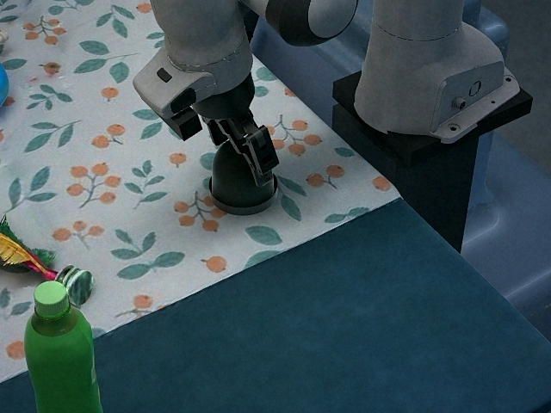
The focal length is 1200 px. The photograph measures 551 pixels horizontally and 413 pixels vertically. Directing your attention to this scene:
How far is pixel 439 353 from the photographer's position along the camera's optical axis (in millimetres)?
1305

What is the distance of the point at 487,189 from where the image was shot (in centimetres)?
212.0

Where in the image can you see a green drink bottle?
(61, 354)

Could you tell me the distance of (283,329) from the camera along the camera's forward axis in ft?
4.365

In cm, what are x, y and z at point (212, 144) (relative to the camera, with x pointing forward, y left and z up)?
(155.2, 8.2, 8.0)

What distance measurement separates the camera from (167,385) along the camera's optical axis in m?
1.275

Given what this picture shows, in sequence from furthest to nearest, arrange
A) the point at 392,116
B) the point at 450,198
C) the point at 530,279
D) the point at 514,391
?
the point at 530,279, the point at 450,198, the point at 392,116, the point at 514,391

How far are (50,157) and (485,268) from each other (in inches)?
31.78

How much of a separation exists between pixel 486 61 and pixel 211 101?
0.411 metres

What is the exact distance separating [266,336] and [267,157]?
20.5 cm

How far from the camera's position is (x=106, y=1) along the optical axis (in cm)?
178.2

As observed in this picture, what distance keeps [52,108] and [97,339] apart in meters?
0.409

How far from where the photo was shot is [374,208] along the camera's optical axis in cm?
146.4

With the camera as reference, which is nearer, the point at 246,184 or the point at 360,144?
the point at 246,184

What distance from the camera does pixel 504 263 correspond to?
79.07 inches

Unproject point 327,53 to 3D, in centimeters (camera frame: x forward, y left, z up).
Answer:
(177.8, -7.7, 22.6)

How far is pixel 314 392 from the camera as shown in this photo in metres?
1.268

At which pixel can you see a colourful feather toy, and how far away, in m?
(73,277), 1.333 m

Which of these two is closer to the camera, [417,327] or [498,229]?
[417,327]
